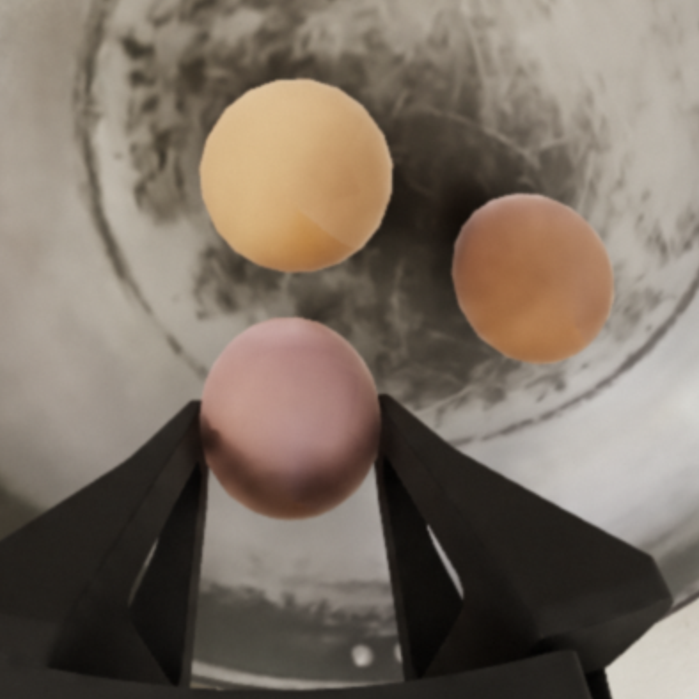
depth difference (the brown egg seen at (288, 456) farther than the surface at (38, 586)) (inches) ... 1.9
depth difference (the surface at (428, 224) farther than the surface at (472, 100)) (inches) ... 0.8
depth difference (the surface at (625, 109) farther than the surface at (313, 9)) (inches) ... 0.9
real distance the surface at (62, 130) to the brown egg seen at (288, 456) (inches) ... 4.2
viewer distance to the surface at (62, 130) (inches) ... 4.4
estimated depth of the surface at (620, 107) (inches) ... 5.1
